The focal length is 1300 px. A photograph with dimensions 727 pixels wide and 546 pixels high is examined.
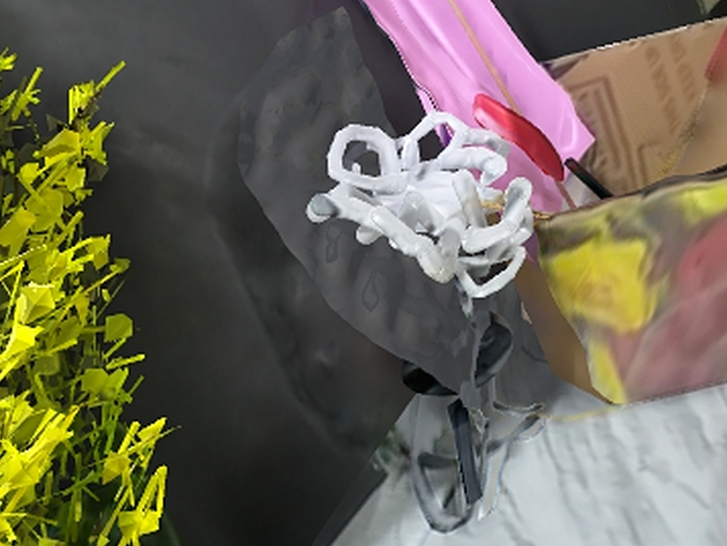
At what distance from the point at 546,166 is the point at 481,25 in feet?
0.240

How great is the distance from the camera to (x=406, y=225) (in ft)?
1.431

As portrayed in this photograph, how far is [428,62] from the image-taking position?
499 mm

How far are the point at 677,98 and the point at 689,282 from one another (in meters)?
0.102

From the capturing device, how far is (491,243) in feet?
1.409

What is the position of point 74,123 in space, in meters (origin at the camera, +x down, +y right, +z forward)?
(-0.043, -0.083, 0.389)

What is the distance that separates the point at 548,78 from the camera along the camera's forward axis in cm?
55.5

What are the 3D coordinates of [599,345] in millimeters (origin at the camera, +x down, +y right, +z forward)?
(29, 94, 511)

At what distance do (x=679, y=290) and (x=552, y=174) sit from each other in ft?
0.221

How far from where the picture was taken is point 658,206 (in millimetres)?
470

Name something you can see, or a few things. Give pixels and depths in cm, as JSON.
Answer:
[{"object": "rose print box", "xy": [679, 257], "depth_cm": 48.5}]

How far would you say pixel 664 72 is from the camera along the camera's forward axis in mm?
548

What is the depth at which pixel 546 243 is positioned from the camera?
0.484m

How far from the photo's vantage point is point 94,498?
37.5 centimetres
